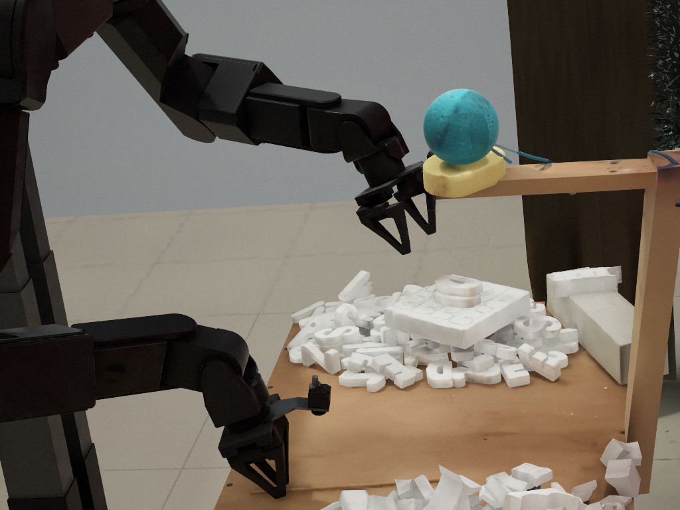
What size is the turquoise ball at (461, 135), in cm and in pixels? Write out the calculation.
Physical span ≈ 8.4 cm
Opposite edges: (461, 88), (461, 164)
Span in the image = 164 - 88 = 76 px
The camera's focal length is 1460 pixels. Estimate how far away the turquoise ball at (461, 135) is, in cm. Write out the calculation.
Depth = focal length * physical span / span in the image = 1460 * 8.4 / 76 = 161.4 cm
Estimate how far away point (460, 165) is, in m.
1.66
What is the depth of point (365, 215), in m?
2.01
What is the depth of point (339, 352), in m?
2.07
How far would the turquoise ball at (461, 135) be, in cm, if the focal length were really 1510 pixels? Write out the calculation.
Depth = focal length * physical span / span in the image = 1510 * 8.4 / 76 = 166.9 cm
